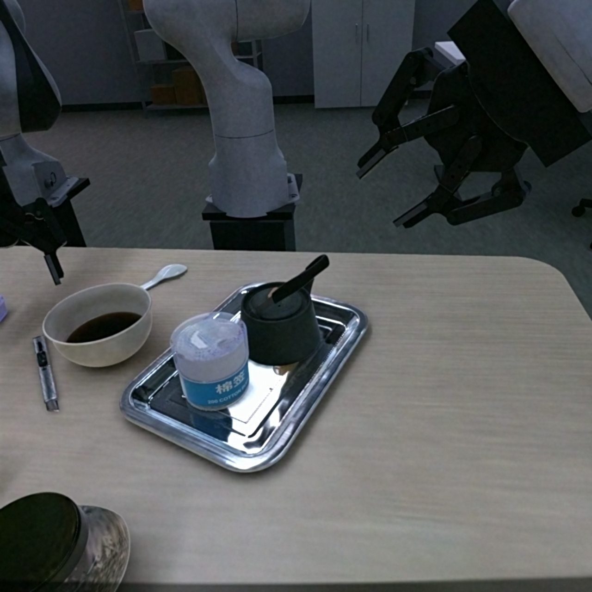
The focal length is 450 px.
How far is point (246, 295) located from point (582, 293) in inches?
67.57

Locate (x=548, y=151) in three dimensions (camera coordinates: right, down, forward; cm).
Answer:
(13.4, -7.7, 24.2)

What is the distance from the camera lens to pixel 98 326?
562mm

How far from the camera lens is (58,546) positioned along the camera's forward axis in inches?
10.45

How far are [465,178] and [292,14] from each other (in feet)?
1.645

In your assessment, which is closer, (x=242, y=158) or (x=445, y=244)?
(x=242, y=158)

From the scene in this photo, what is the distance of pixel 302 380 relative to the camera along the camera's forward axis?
1.615 ft

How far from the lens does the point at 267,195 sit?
2.724ft

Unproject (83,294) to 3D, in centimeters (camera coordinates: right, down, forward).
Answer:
(-26.4, -0.2, 56.3)

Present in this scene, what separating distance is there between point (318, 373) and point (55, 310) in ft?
1.043

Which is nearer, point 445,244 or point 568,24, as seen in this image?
point 568,24

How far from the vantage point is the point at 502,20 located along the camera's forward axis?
225 mm

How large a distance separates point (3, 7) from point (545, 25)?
62.8cm

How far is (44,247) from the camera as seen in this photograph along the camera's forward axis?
0.547 m

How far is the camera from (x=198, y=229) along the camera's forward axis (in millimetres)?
2460

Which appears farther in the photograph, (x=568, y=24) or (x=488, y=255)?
(x=488, y=255)

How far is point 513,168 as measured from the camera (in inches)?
12.79
